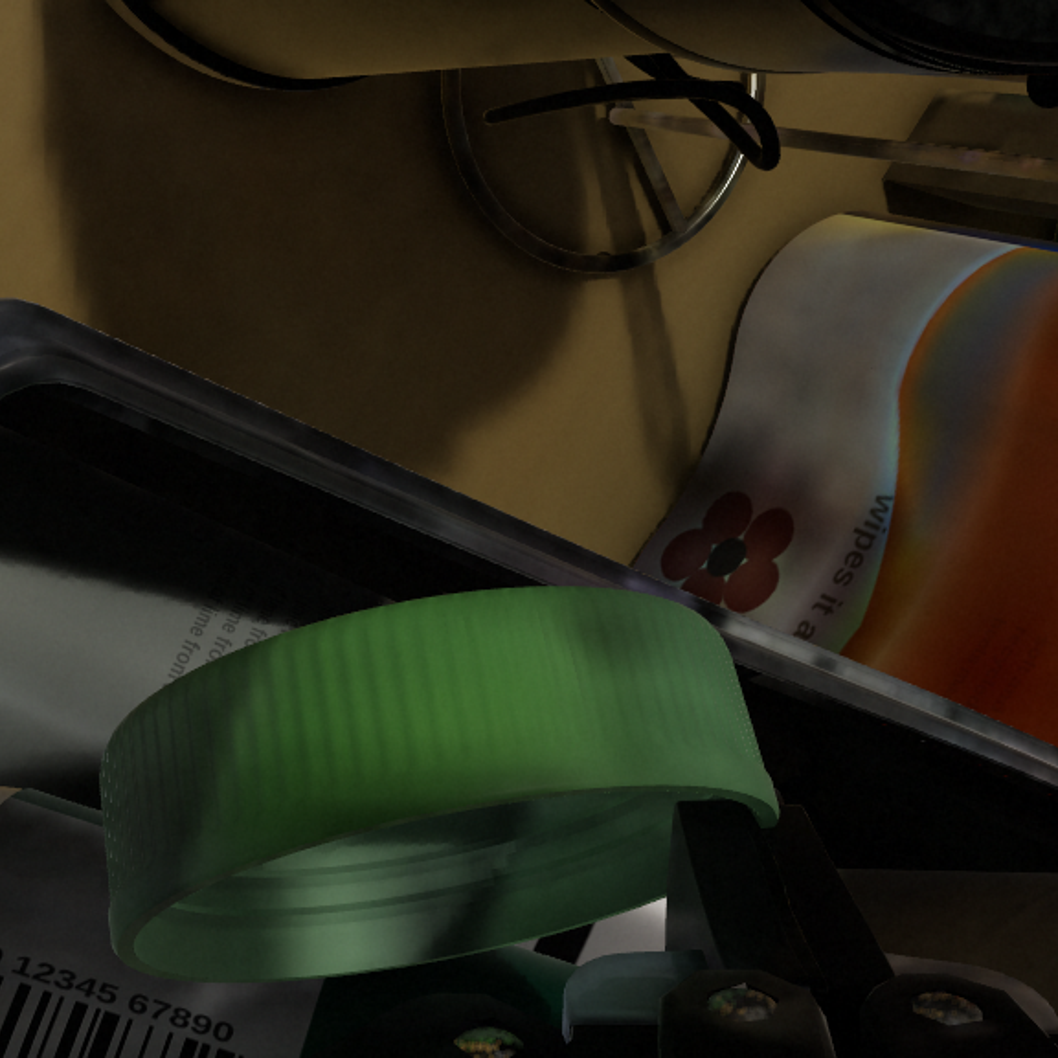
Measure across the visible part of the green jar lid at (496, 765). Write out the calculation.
Actual size ≈ 5.5 cm
Opposite edges: (104, 844), (749, 715)
Size in pixels = √((749 - 104)² + (844 - 715)²) = 658 px
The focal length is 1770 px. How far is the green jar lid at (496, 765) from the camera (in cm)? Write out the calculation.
Distance = focal length · actual size / size in pixels = 1770 · 5.5 / 658 = 14.8 cm
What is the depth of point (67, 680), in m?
0.25
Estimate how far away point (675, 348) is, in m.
0.67
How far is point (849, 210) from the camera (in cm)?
69.1
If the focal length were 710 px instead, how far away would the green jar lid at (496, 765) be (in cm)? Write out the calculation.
Distance = focal length · actual size / size in pixels = 710 · 5.5 / 658 = 5.9 cm
